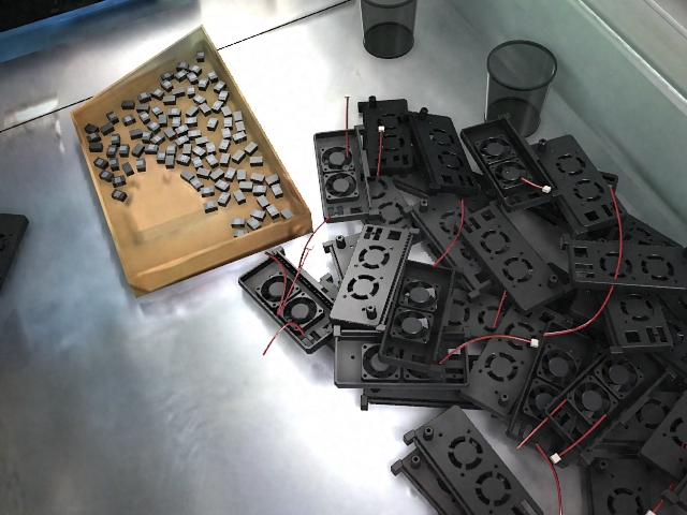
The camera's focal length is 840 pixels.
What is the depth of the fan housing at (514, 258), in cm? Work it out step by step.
Actual span ~ 6.0 cm
Opposite edges: (491, 277), (531, 245)
Apparent span = sqrt((531 - 491)**2 + (277 - 245)**2) = 51 px
Distance from the camera = focal length * actual span / apparent span = 840 * 6.0 / 51 = 98.8 cm
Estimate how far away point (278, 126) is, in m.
1.119
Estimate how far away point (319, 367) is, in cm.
91.9
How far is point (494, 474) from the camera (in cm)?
81.3
